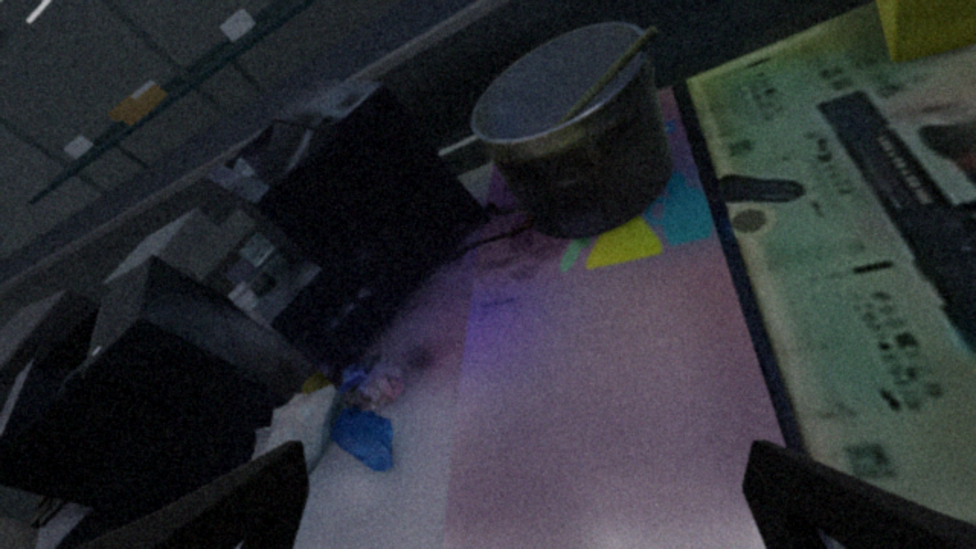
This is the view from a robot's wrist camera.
vertical error from the tool axis to the green stick, wrist view ... up: 3.3 inches
the green stick lateral side relative to the gripper ... right
TCP lateral offset to the dark case @ (385, 241) ... left: 3.7 inches
point (580, 287) offset from gripper (L/R) ... right: 2.2 inches
point (650, 237) lateral offset from jaws ... right: 4.1 inches
fingertip-to-point (699, 426) lateral offset ... right: 3.8 inches
forward reach from the gripper tips to the green stick ... 10.4 inches
